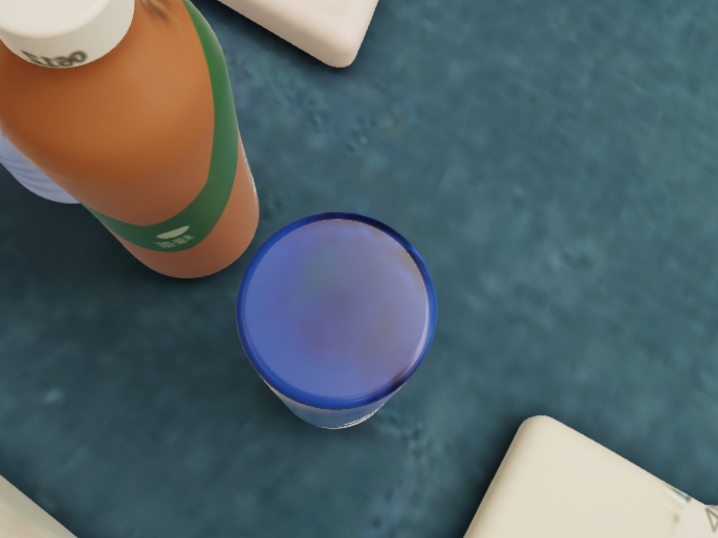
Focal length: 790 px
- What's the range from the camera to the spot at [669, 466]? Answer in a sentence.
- The estimated depth of the spot at [669, 466] from the camera is 0.347 m.
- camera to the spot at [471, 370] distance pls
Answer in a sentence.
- The camera is separated from the spot at [471, 370] by 0.353 m.
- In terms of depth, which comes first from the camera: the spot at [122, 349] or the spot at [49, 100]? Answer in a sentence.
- Looking at the spot at [122, 349] and the spot at [49, 100], the camera sits closer to the spot at [49, 100].
